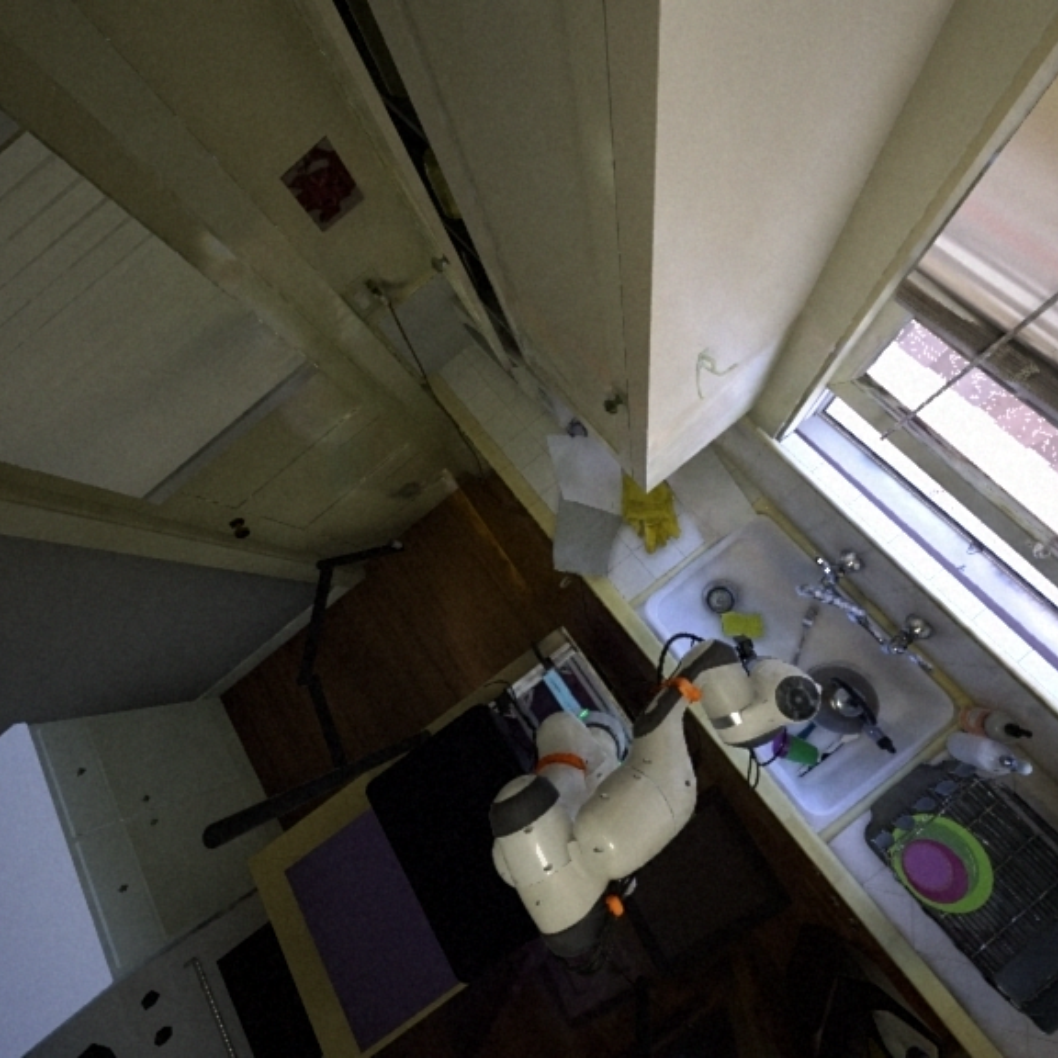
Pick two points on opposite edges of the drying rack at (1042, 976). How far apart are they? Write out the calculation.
Real span ≈ 33.4 cm
Edges: (947, 938), (1054, 830)
Span in the image = √((1054 − 947)² + (938 − 830)²) = 152 px
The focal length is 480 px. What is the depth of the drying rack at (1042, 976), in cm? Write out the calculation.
Depth = focal length × real span / span in the image = 480 × 33.4 / 152 = 105.5 cm
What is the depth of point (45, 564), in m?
1.361
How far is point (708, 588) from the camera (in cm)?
157.1
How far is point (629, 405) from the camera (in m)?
0.774
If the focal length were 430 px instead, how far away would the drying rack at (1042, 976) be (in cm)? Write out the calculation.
Depth = focal length × real span / span in the image = 430 × 33.4 / 152 = 94.5 cm
